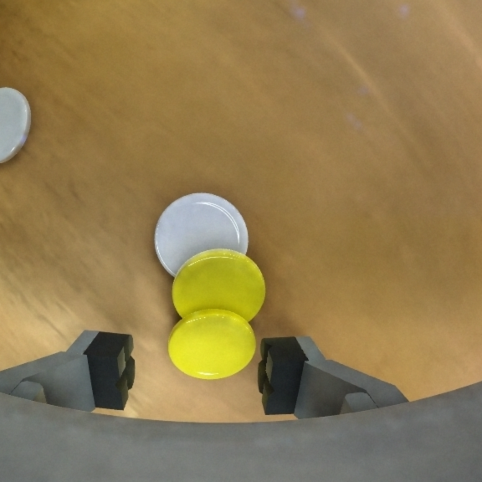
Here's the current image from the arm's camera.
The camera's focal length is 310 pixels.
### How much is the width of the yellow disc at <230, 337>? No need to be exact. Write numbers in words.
three centimetres

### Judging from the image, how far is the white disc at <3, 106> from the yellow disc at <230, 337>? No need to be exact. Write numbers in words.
twelve centimetres

